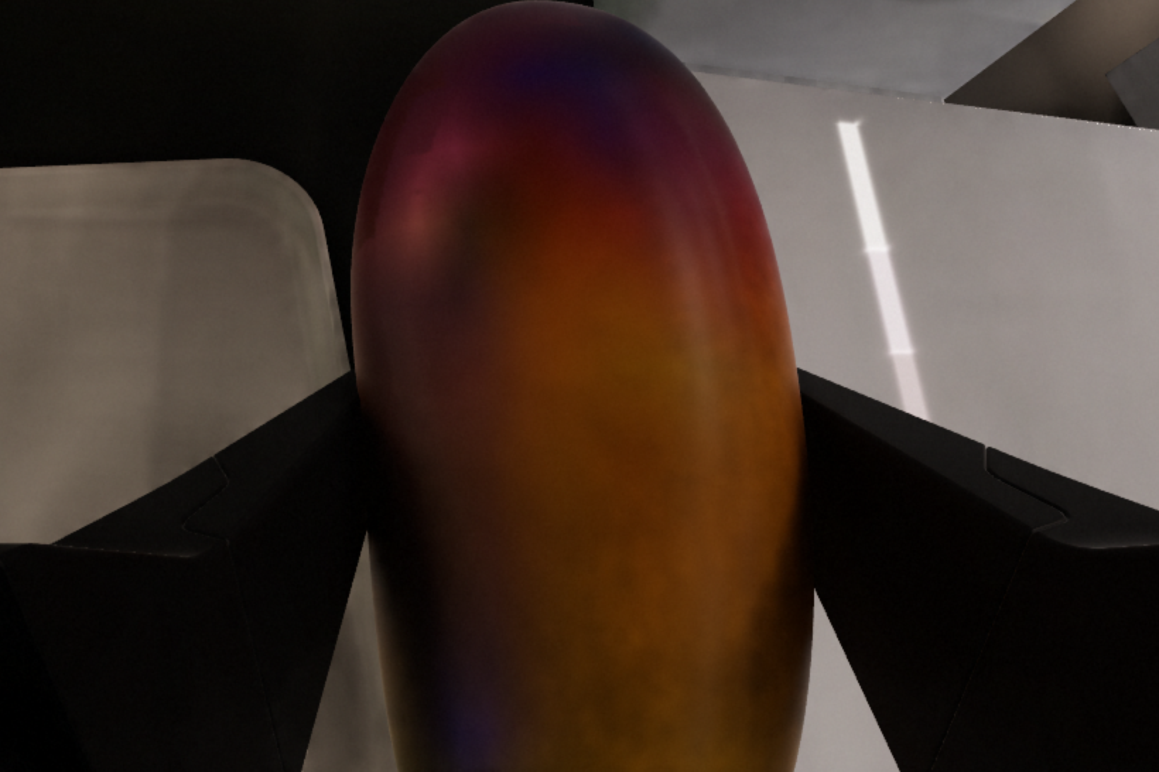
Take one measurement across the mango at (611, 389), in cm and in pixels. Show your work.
Actual span ≈ 5.4 cm
Edge pixels: (361, 408), (797, 375)
Span in the image = √((797 − 361)² + (408 − 375)²) = 437 px
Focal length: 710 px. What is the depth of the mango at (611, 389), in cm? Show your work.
Distance from the camera = focal length × actual span / span in the image = 710 × 5.4 / 437 = 8.8 cm
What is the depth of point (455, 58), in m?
0.098
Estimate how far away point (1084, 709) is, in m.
0.055
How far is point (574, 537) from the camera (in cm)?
7.6
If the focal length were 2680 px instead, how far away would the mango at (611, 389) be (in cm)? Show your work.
Distance from the camera = focal length × actual span / span in the image = 2680 × 5.4 / 437 = 33.1 cm
